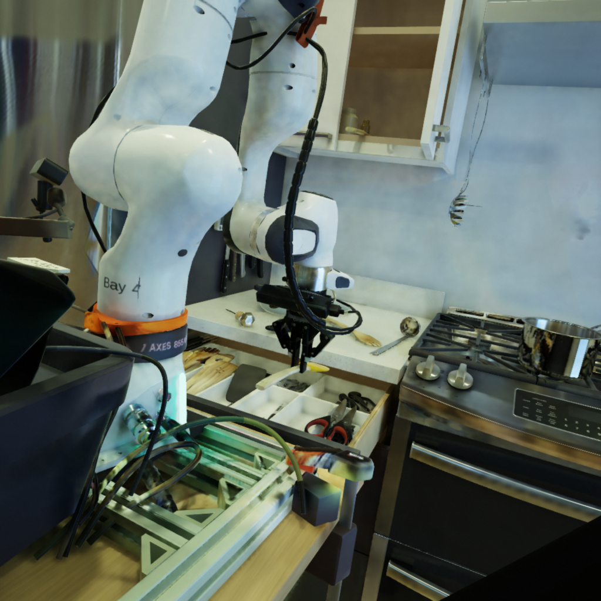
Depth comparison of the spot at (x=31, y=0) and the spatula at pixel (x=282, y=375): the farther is the spot at (x=31, y=0).
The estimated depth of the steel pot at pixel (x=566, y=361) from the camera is 1003mm.
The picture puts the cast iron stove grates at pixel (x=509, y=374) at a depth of 1037mm.
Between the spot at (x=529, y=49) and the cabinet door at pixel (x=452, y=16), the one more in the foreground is the cabinet door at pixel (x=452, y=16).
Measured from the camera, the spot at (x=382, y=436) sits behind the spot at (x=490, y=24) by 526mm.
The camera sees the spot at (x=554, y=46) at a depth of 1131mm.
